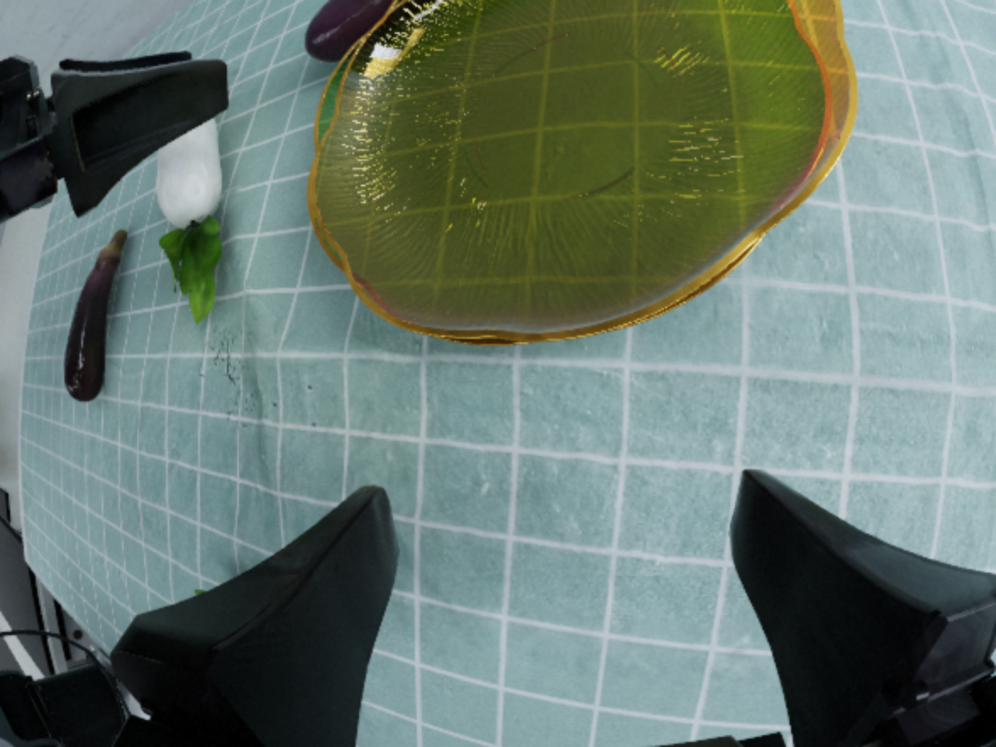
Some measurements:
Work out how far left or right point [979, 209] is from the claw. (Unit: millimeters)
199 millimeters to the right

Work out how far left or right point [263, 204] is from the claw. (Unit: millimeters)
186 millimeters to the left

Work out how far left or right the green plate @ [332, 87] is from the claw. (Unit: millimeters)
119 millimeters to the left

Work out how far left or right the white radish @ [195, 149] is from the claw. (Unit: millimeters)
245 millimeters to the left

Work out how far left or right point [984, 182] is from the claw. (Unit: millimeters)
206 millimeters to the right

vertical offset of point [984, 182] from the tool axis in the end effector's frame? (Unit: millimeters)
104 millimeters up

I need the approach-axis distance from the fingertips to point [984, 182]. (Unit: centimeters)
Around 8.5 centimeters

